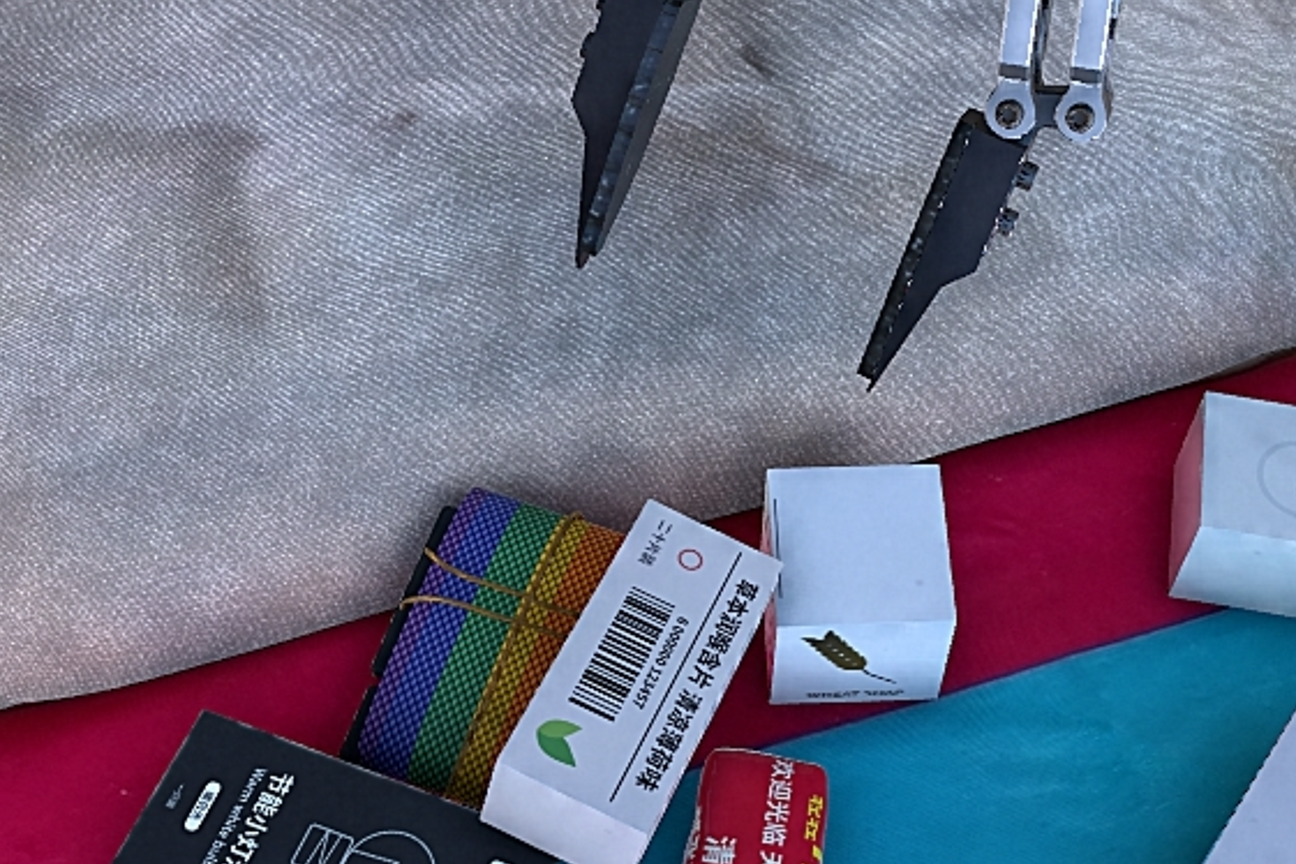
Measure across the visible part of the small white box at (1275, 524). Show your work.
Real span ≈ 5.1 cm
Edge pixels: (1261, 612), (1295, 406)
Span in the image = √((1295 - 1261)² + (612 - 406)²) = 209 px
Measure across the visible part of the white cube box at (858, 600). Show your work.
Real span ≈ 5.6 cm
Edge pixels: (853, 466), (862, 701)
Span in the image = √((862 - 853)² + (701 - 466)²) = 235 px
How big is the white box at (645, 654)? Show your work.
Real span ≈ 7.7 cm
Edge pixels: (547, 852), (710, 526)
Span in the image = √((710 - 547)² + (852 - 526)²) = 364 px
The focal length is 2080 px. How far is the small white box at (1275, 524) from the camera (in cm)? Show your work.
Depth = focal length · real span / span in the image = 2080 · 5.1 / 209 = 50.8 cm
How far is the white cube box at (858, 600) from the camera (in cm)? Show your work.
Depth = focal length · real span / span in the image = 2080 · 5.6 / 235 = 49.6 cm
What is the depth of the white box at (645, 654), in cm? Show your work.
Depth = focal length · real span / span in the image = 2080 · 7.7 / 364 = 44.0 cm
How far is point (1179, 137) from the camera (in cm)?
55.5
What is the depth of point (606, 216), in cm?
41.2
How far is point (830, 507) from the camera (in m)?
0.476
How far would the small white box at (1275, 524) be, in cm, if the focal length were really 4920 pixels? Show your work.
Depth = focal length · real span / span in the image = 4920 · 5.1 / 209 = 120.1 cm
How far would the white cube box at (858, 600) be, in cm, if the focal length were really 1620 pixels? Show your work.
Depth = focal length · real span / span in the image = 1620 · 5.6 / 235 = 38.6 cm
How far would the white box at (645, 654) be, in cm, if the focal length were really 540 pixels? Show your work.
Depth = focal length · real span / span in the image = 540 · 7.7 / 364 = 11.4 cm
